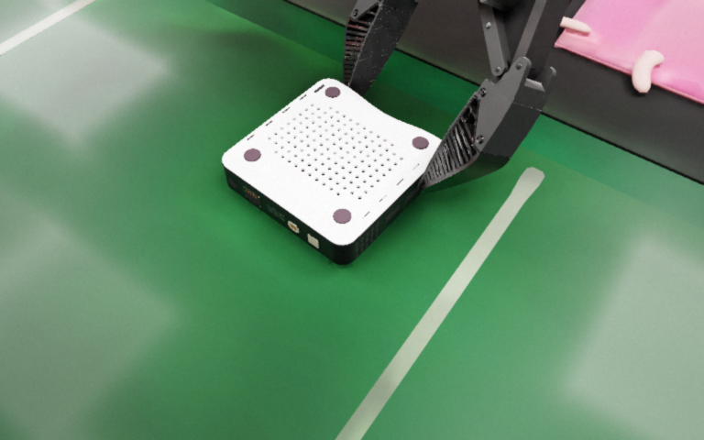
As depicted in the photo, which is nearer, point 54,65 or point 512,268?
point 512,268

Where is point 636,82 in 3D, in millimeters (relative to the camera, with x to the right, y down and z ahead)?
(202, -97, 422)

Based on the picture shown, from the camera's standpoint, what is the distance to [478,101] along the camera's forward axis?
31.2 cm

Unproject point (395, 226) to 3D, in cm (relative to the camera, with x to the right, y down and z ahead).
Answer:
(2.6, 0.4, 35.7)

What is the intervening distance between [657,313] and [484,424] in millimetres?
119

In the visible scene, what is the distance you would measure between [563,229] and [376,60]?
16.4 cm

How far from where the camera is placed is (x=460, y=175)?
330mm

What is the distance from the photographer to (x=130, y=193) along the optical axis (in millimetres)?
372

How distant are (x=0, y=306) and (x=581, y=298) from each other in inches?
12.57

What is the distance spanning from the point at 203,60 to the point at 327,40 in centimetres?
9.6

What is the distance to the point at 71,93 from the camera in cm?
42.8

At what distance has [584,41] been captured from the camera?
0.454 metres

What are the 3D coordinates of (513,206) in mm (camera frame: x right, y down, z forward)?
(100, -8, 367)

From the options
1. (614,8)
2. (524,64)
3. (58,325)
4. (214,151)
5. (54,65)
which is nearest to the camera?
(524,64)

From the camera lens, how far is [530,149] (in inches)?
15.57

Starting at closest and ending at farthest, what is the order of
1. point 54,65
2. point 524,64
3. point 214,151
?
point 524,64
point 214,151
point 54,65

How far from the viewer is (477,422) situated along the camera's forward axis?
288 mm

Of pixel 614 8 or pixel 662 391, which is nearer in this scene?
pixel 662 391

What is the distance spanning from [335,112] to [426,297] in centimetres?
13.2

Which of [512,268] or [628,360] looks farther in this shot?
[512,268]

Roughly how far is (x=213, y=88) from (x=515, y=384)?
0.288m

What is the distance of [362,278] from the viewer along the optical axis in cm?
33.6

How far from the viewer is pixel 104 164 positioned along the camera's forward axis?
1.269ft
